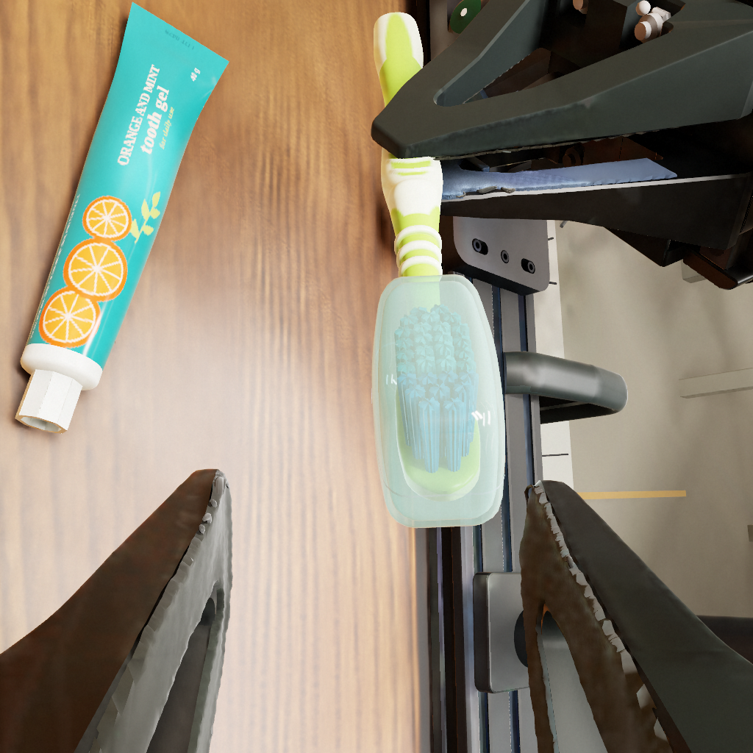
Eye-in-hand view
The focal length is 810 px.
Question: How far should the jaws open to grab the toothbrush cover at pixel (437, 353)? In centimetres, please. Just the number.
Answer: 1.8

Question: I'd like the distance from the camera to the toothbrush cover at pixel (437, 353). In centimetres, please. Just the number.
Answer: 10.9

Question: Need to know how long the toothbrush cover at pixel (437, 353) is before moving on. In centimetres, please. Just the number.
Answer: 3.8

